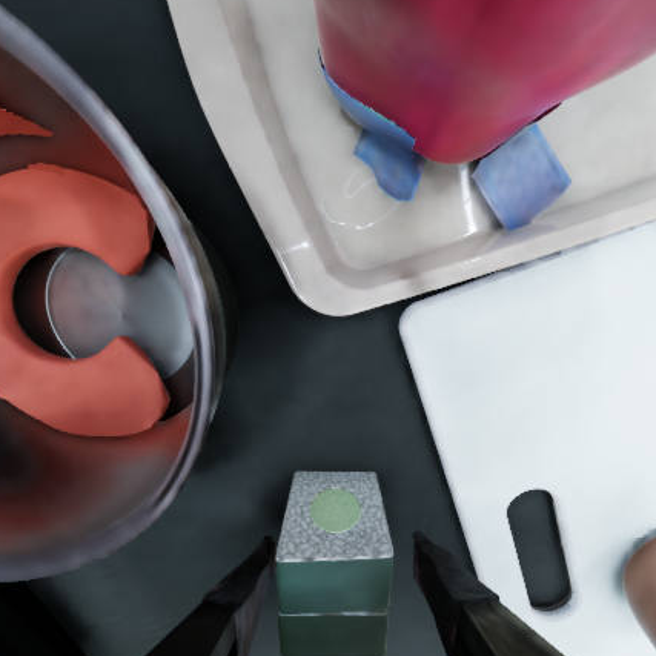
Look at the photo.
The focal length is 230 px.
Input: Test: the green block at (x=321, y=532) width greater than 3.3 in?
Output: No
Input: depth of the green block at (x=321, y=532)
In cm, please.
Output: 8 cm
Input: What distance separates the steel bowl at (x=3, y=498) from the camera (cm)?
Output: 7 cm
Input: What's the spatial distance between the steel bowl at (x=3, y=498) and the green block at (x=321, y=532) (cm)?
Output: 10 cm
